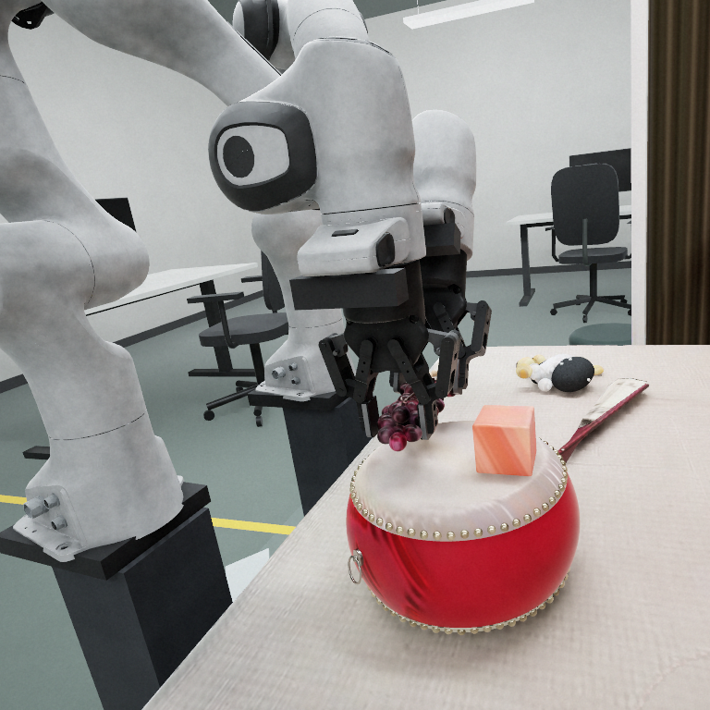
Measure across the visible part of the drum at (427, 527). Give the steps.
Actual size ≈ 21.8 cm
Edge pixels: (345, 527), (579, 527)
Size in pixels = 579 − 345 = 234 px
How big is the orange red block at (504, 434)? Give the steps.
Actual size ≈ 6.6 cm
Edge pixels: (504, 406), (504, 474)
Size in pixels = 474 − 406 = 68 px
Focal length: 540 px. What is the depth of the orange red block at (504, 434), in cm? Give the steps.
Distance = focal length × actual size ÷ size in pixels = 540 × 6.6 ÷ 68 = 52.4 cm
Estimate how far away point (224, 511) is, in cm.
202.5
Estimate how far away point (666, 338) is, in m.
1.450
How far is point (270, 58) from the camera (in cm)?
86.3
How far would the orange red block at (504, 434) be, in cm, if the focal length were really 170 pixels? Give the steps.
Distance = focal length × actual size ÷ size in pixels = 170 × 6.6 ÷ 68 = 16.5 cm
